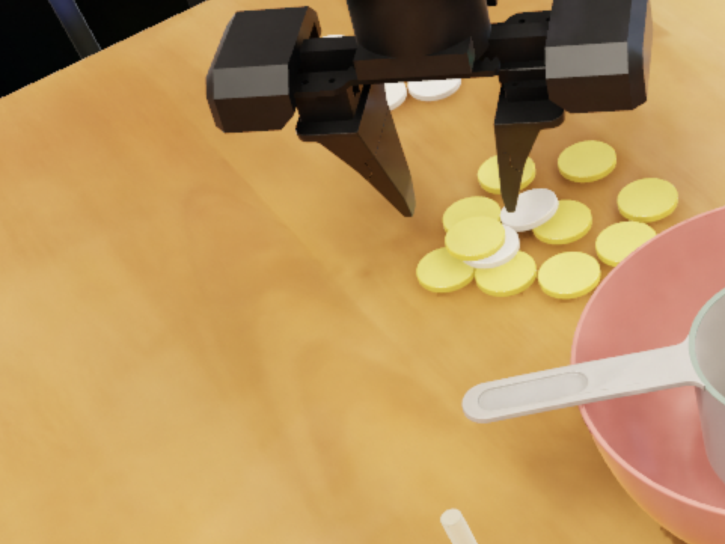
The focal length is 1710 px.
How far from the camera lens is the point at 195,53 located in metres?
0.98

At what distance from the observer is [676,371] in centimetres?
62.3

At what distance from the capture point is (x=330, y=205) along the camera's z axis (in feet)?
2.80

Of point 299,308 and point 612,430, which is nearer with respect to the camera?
point 612,430

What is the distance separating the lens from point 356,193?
2.807 feet

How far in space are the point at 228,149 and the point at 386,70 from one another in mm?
219

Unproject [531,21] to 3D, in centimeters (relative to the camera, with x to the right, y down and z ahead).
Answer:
(7.2, -10.7, 73.0)

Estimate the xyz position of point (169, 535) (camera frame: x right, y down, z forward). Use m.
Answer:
(-0.080, 0.110, 0.712)

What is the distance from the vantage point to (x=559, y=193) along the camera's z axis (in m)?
0.82

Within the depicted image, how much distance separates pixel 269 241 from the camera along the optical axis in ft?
2.76

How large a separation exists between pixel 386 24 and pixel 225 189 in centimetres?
21.6

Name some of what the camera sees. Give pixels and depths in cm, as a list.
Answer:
- stick [455,522]: 55.5 cm
- yellow coin [483,240]: 79.0 cm

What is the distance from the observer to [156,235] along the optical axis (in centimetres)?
86.6

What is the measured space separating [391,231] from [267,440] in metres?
0.14

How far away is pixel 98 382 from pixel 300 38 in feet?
0.61

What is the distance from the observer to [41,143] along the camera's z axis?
0.95 m
